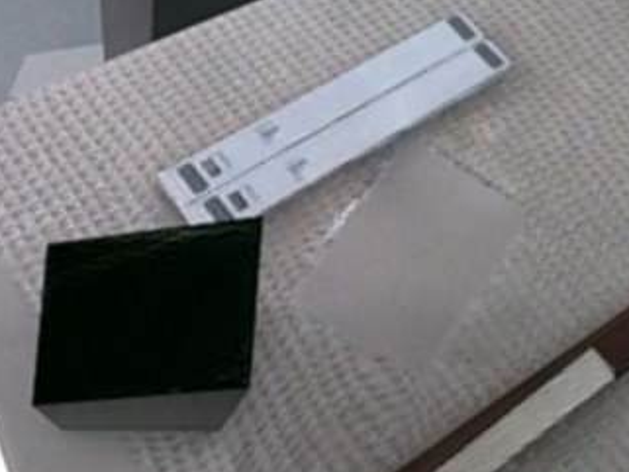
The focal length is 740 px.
Question: Find the depth of the long white slab near (285, 147).
Answer: 51.8cm or so.

Question: Pick the farther one: the spot at pixel (249, 353) or the spot at pixel (187, 424).
Answer: The spot at pixel (187, 424), I'd say.

Question: Do you think the black box near (118, 328) or the spot at pixel (430, 32) is closer to the camera?
Answer: I'd say the black box near (118, 328).

Question: What distance is the spot at pixel (126, 365) from the camera at?
Answer: Close to 34.8cm.

